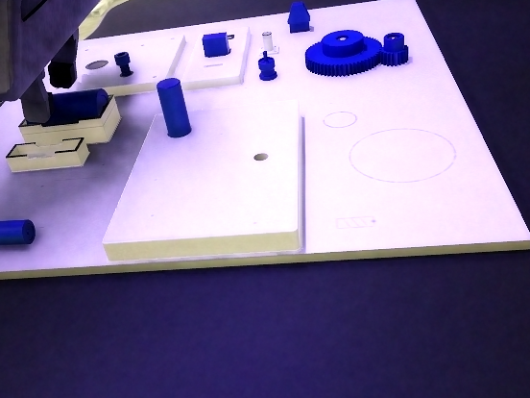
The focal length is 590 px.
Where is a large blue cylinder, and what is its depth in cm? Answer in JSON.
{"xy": [84, 109], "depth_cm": 43.5}
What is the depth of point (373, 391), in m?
0.238
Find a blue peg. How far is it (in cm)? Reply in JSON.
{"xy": [168, 86], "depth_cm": 38.2}
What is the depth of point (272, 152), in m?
0.363
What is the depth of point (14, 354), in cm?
28.9
